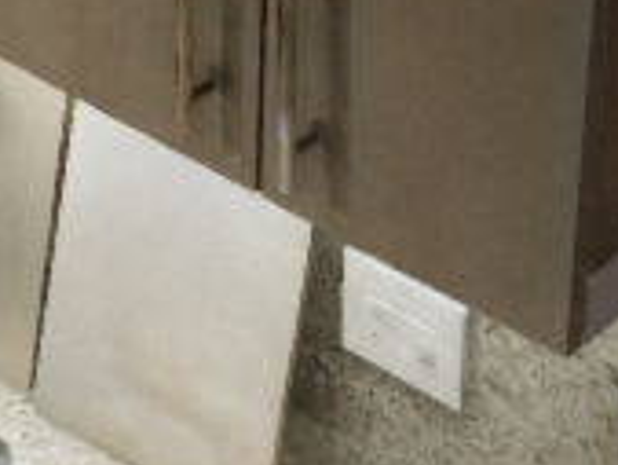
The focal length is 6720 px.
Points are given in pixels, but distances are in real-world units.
1. Tell me the distance between pixel (561,177) and pixel (447,261).
Around 0.15 meters
2. how far is it pixel (1,225) to pixel (579,305)
Around 0.92 meters
3. How far back from the lens is pixel (561,393)?
Around 5.00 meters
4. Of the two, pixel (276,378) and pixel (561,177), which one is farther back?
Pixel (276,378)
5. Who's farther from the camera here, pixel (1,225) or pixel (572,155)?
Pixel (1,225)
6. How far is pixel (572,155) to pixel (276,378)?
Around 0.80 meters
7. camera to pixel (579,305) distance pls
Around 4.47 meters
8. Quick one: depth of pixel (447,261)?
Around 4.52 meters
